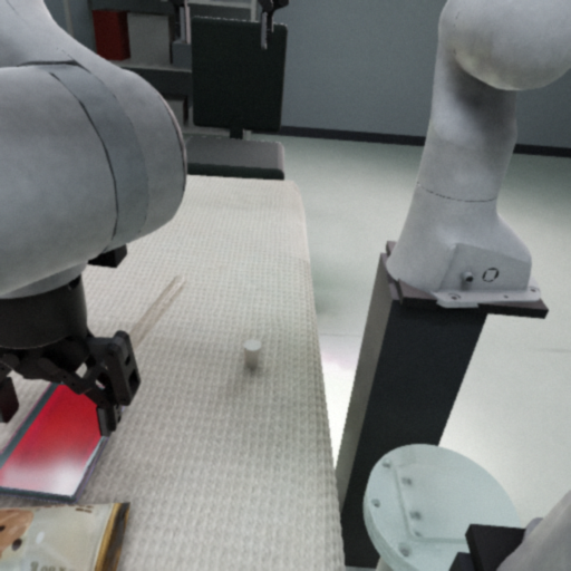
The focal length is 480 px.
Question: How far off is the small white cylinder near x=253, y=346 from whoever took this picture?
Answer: ~53.1 centimeters

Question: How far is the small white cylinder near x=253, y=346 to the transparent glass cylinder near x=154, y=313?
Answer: ~13.7 centimeters

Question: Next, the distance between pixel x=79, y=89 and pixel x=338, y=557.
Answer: ~36.3 centimeters

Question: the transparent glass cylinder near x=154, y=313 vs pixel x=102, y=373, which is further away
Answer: the transparent glass cylinder near x=154, y=313

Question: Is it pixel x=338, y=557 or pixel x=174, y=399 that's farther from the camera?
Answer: pixel x=174, y=399

